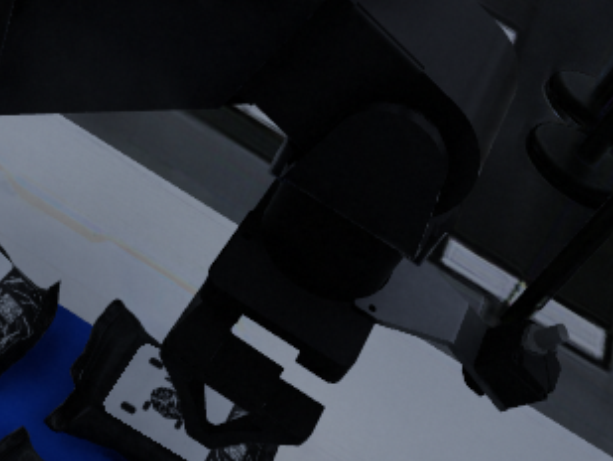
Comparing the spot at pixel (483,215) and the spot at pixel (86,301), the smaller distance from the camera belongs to the spot at pixel (86,301).
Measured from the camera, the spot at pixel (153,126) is 81 inches away.
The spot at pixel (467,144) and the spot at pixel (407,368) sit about 20 inches from each other.
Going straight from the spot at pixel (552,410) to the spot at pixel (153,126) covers 40 inches.
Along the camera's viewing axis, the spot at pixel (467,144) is 12 inches out.
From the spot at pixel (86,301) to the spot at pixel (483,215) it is 70 inches.
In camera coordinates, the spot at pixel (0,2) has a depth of 8 inches.
